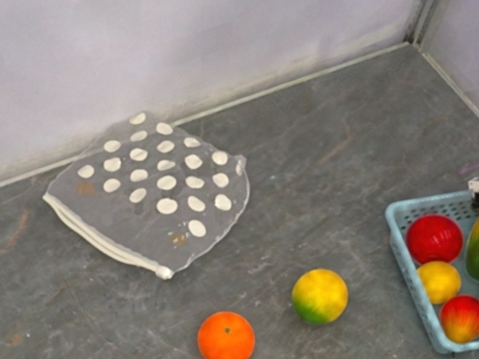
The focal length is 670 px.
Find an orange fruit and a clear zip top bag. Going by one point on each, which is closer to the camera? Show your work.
Orange fruit: pixel (228, 335), depth ≈ 89.1 cm
Clear zip top bag: pixel (133, 170), depth ≈ 108.5 cm
Comparison: 89.1 < 108.5
Closer to the camera: orange fruit
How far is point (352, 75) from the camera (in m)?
1.206
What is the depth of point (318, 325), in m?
0.965
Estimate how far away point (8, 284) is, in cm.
101.6
